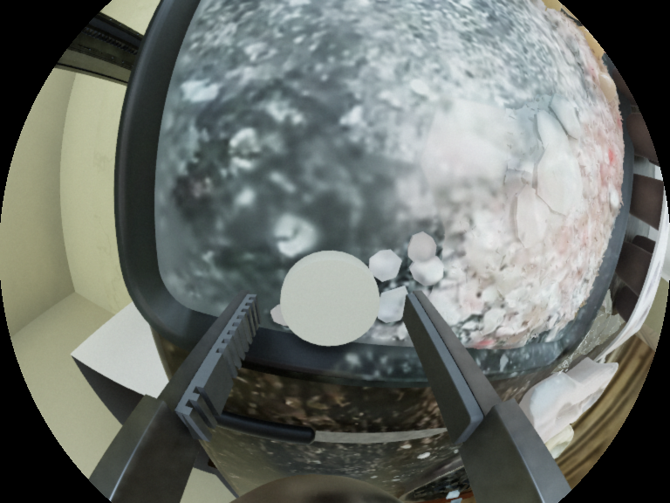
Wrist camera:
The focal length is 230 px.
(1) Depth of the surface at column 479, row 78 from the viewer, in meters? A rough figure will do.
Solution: 0.07 meters
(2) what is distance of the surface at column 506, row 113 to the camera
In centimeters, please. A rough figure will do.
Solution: 7 centimeters
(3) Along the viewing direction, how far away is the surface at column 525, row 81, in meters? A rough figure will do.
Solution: 0.06 meters
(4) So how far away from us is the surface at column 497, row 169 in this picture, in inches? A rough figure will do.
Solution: 3 inches
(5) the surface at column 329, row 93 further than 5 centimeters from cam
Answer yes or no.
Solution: yes
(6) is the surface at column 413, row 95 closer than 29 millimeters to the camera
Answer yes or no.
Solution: no
